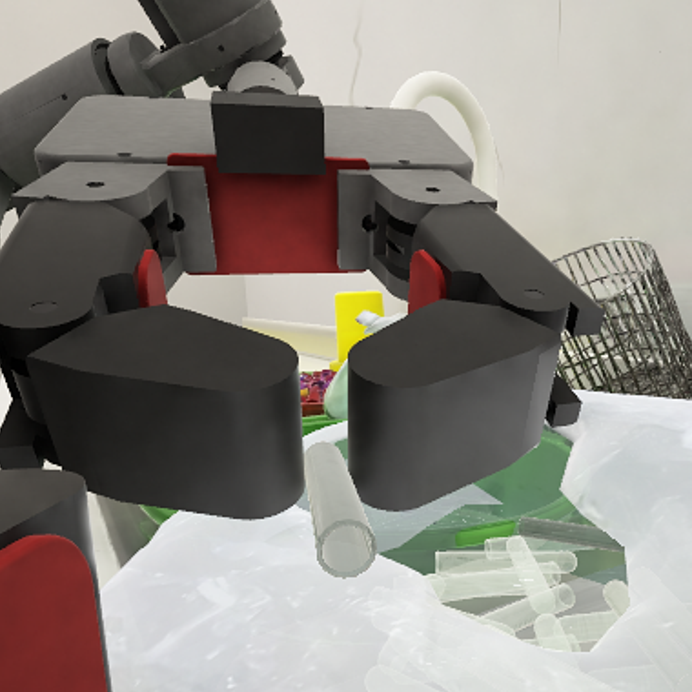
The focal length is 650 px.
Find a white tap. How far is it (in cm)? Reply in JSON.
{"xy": [430, 79], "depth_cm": 61.6}
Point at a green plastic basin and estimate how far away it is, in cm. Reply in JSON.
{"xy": [499, 529], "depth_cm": 37.3}
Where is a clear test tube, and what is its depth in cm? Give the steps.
Position in the image: (335, 508)
Endpoints: (311, 513), (362, 505)
Size in the image = sqrt((362 - 311)^2 + (513 - 505)^2) = 52 px
Physical size: about 1.1 cm
Distance = focal length * physical size / size in the image = 650 * 1.1 / 52 = 13.8 cm
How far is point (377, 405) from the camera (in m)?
0.149
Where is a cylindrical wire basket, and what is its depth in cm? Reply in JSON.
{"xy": [656, 268], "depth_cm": 52.4}
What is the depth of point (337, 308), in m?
1.011
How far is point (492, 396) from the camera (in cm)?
16.3
